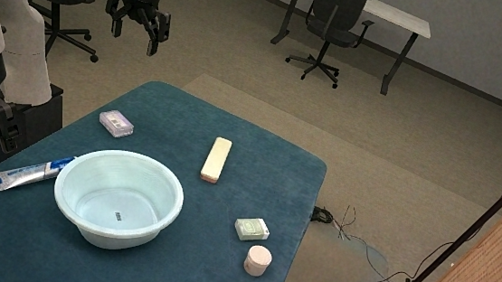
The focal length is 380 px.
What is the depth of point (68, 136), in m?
1.002
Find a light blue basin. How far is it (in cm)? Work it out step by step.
Position in the image: (98, 195)
Endpoints: (84, 155), (155, 235)
Size in pixels = √((155 − 84)² + (235 − 155)²) = 107 px
True size ≈ 23.9 cm
Distance = focal length × true size / size in pixels = 380 × 23.9 / 107 = 84.9 cm
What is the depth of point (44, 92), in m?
1.060
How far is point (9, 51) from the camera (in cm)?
94.7
